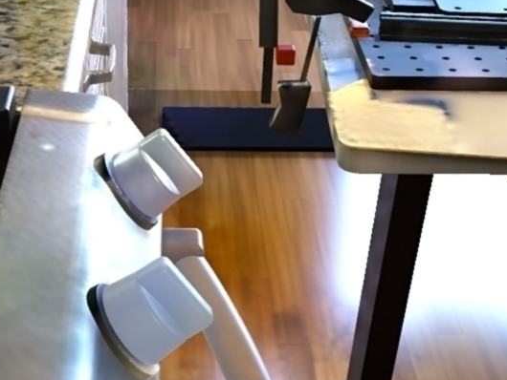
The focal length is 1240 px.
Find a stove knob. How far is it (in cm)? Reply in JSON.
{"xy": [176, 310], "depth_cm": 56.6}
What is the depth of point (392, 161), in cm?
85.1
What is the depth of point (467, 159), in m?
0.854
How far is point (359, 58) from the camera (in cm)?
98.5
